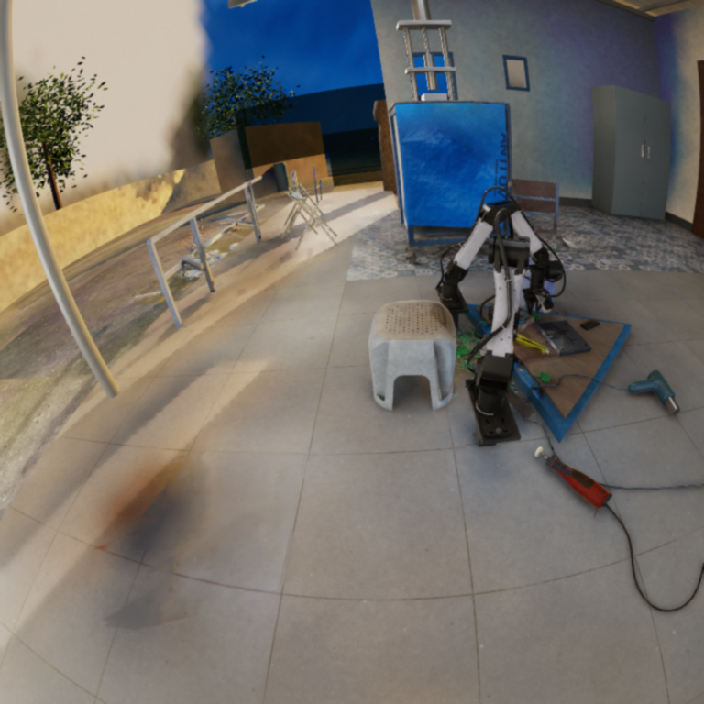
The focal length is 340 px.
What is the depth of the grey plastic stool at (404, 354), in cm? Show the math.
True span ≈ 25.1 cm
Edges: (369, 354), (455, 354)
Span in pixels = 455 - 369 = 86 px
Depth = focal length × true span / span in pixels = 340 × 25.1 / 86 = 99.2 cm
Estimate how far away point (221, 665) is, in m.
0.453
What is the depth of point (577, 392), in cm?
89.3
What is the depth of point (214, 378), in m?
1.303
